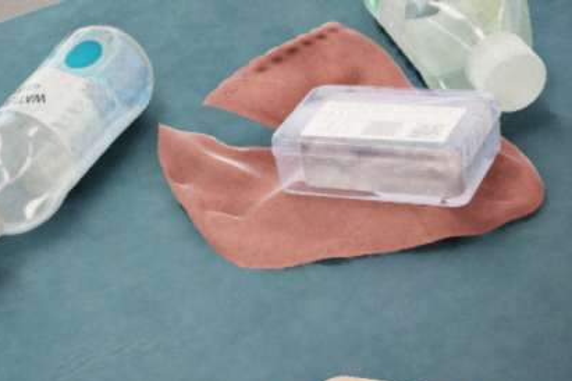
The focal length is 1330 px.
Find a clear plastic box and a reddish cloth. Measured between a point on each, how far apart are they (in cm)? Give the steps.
Clear plastic box: at (350, 148), depth ~ 57.4 cm
Reddish cloth: at (191, 161), depth ~ 65.2 cm
Difference across the image ~ 7.0 cm
Depth difference = 65.2 - 57.4 = 7.8 cm
Distance = sqrt(difference across the image**2 + depth difference**2) = sqrt(7.0**2 + 7.8**2) = 10.5 cm
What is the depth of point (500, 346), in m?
0.527
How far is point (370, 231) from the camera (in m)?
0.589
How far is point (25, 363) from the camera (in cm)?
58.8
